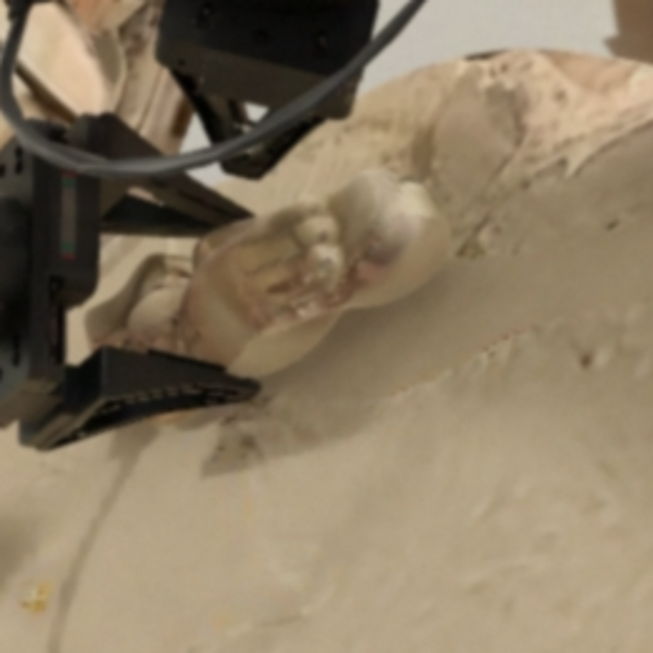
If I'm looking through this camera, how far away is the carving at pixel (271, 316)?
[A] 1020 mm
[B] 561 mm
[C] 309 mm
A
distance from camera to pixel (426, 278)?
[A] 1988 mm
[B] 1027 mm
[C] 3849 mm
B
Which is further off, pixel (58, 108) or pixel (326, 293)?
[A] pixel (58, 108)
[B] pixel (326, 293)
A
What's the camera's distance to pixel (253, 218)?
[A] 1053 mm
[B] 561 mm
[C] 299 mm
A
